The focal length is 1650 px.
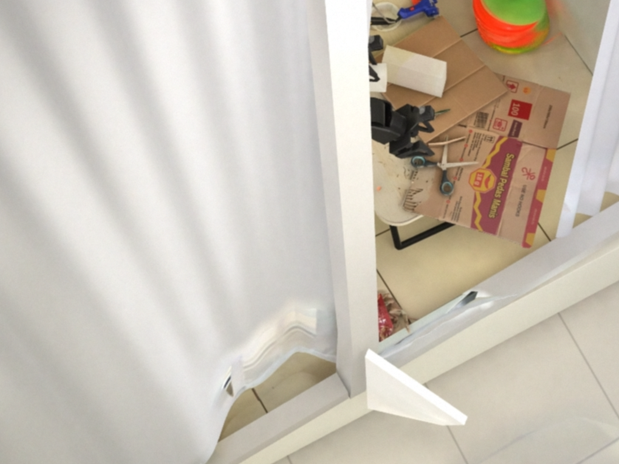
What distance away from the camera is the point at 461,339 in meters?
3.96

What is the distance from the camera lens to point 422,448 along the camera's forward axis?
4021 mm

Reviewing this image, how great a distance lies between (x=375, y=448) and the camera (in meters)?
4.03

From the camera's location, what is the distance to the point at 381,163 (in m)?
3.83

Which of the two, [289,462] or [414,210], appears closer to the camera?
[414,210]

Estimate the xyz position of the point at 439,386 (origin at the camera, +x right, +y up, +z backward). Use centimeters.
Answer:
(32.1, -38.4, -408.6)

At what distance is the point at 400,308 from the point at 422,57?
0.60 m

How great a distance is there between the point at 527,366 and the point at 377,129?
0.87 meters

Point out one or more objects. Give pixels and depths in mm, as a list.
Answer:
- printed flattened cardboard box [501, 136]: 3842 mm
- white foam block [402, 67]: 3850 mm

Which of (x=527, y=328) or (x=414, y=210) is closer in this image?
(x=414, y=210)

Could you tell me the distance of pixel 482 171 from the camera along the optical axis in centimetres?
380.6

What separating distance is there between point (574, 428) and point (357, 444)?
1.737ft

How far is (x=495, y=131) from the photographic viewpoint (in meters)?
3.85

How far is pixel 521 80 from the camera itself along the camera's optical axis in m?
3.90

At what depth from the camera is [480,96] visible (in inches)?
152.96

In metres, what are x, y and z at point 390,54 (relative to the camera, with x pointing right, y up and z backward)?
(0.190, 0.418, -3.866)

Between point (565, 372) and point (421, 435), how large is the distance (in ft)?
1.29
